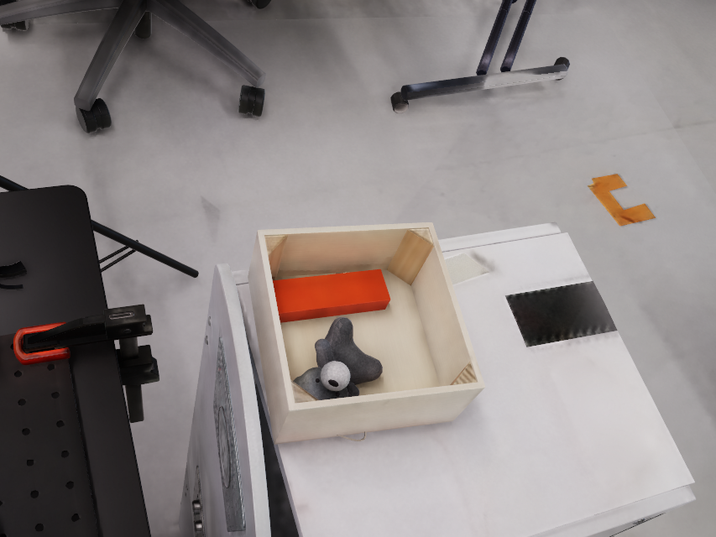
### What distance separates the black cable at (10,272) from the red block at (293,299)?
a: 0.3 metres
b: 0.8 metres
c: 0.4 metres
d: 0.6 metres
a

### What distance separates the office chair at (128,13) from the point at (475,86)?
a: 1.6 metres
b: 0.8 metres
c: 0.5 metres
b

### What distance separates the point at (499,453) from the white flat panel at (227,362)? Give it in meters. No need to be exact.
0.2 metres.

